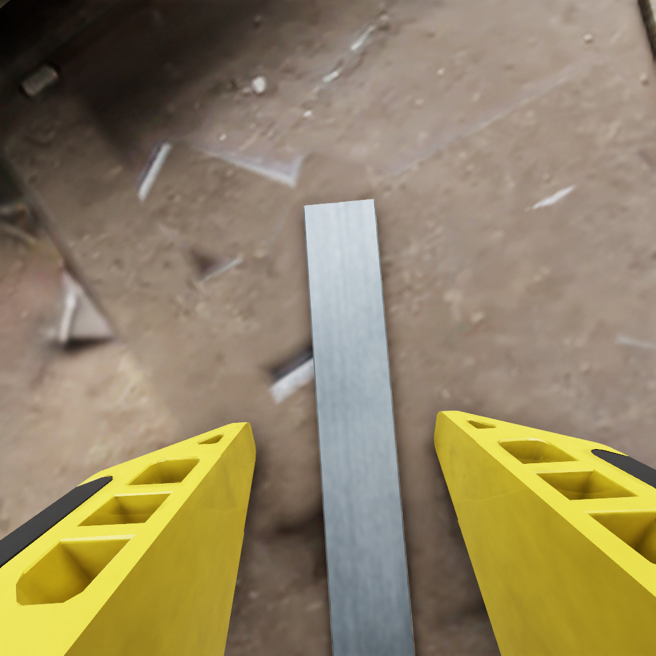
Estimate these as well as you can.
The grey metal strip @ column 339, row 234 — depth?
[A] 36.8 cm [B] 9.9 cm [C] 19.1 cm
B
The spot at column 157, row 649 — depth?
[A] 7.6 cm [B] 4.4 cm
B
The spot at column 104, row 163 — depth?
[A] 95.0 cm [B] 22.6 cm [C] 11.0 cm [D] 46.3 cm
C
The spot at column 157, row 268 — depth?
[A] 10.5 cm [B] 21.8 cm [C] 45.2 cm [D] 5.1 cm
A
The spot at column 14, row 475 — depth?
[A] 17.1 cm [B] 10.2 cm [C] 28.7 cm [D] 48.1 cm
B
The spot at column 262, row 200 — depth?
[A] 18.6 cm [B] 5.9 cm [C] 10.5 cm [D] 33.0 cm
C
